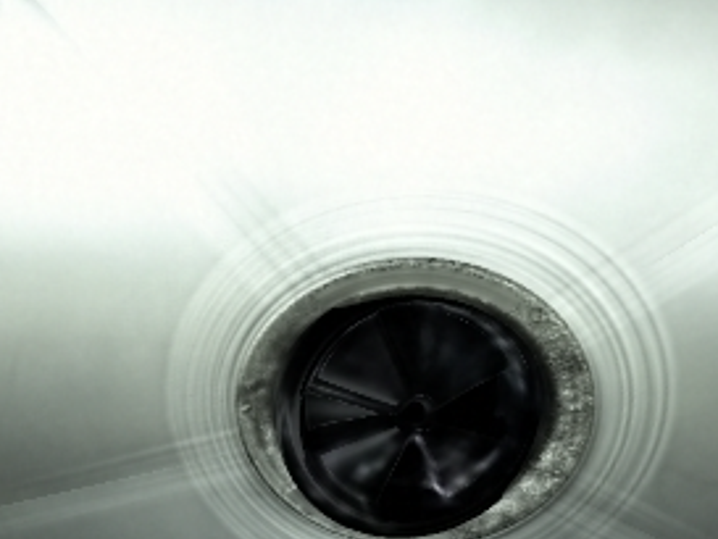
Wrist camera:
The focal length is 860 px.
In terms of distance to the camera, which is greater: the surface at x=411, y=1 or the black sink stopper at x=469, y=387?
The black sink stopper at x=469, y=387.

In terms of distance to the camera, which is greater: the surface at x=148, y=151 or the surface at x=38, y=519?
The surface at x=38, y=519.

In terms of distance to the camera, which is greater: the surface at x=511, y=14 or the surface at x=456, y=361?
The surface at x=456, y=361.

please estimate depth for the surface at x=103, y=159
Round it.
Around 24 centimeters.

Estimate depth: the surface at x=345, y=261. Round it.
Around 26 centimeters.

